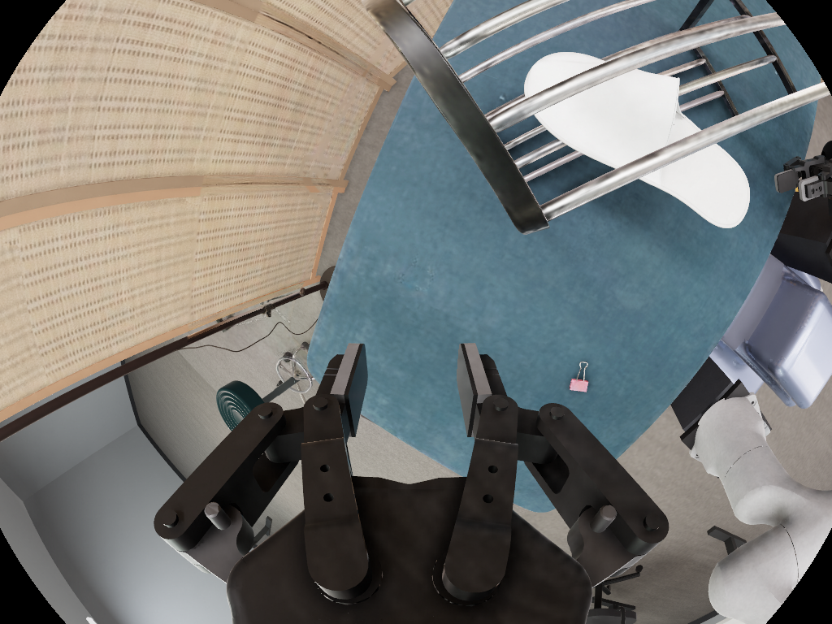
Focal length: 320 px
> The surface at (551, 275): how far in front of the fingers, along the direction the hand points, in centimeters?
Roughly 34.6 cm.
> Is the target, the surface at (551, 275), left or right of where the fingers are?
Right for the surface at (551, 275).
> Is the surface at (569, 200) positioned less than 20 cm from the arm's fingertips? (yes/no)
Yes
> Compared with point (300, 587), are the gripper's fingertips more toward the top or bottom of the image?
The gripper's fingertips are closer to the top edge than point (300, 587).
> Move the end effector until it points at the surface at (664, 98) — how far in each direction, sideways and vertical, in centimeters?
I'd say 19.6 cm to the right and 16.3 cm up.
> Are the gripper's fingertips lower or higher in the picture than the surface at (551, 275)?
In the picture, the gripper's fingertips appear lower than the surface at (551, 275).
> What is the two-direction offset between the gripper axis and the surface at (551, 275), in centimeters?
To line the gripper up with the surface at (551, 275) in its own frame, it should move 21.9 cm to the right and 7.8 cm down.
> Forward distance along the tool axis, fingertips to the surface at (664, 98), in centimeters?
Close to 10.1 cm.
